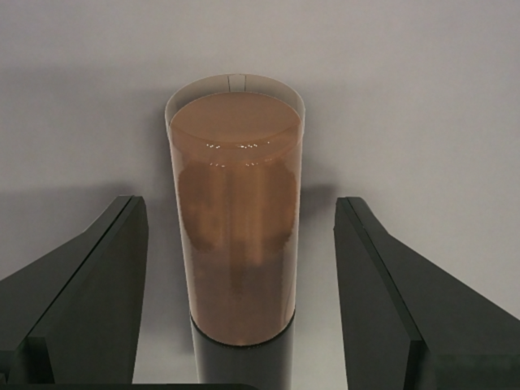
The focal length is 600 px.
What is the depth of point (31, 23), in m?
0.14
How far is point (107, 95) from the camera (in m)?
0.15
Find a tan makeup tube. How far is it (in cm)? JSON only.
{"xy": [240, 154], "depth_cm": 12.7}
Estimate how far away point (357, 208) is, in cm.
15.2
